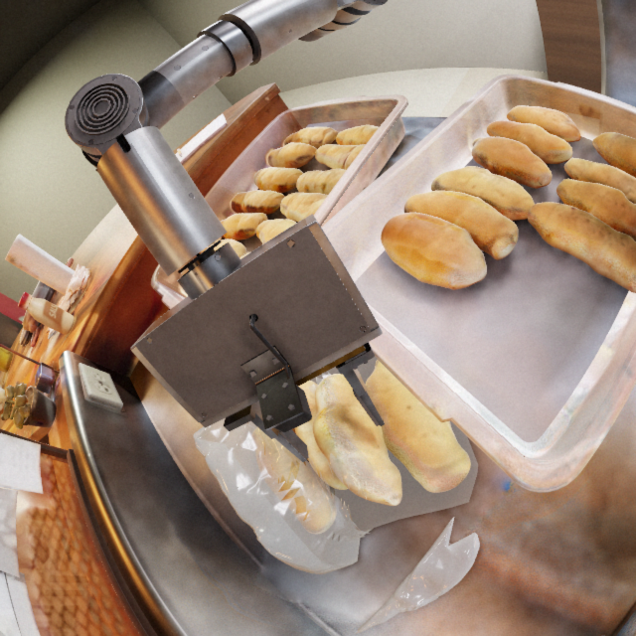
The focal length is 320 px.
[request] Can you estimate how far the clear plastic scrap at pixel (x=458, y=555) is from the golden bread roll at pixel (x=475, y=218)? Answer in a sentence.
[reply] It comes to 13.4in.
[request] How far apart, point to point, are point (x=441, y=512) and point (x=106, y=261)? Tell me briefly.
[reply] Straight line: 29.5in.
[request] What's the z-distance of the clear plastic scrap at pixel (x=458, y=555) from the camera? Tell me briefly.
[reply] Around 7.8in.
